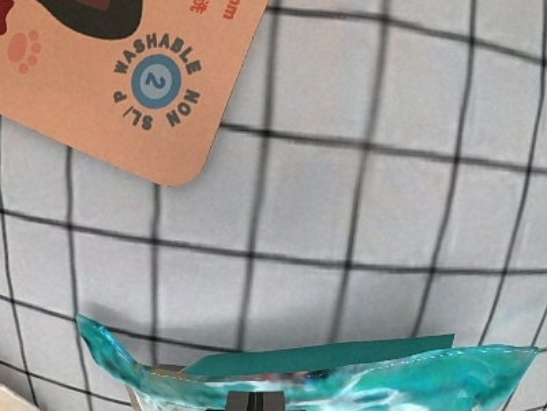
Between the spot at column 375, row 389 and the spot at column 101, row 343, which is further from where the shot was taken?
The spot at column 101, row 343.
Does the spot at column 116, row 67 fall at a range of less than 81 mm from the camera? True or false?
False.
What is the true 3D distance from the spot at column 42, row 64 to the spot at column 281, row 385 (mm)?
151 mm.
